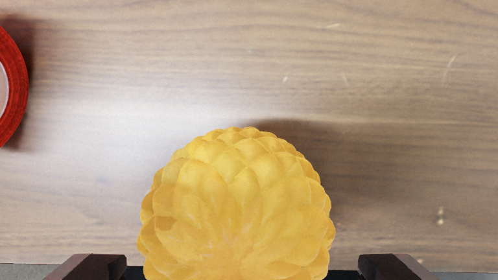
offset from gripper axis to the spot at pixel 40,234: 14cm left / 3cm down
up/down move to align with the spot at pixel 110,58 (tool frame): 9cm up
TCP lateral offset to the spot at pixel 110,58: 9cm left
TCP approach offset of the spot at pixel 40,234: 10cm
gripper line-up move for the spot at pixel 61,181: 13cm left / 1cm up
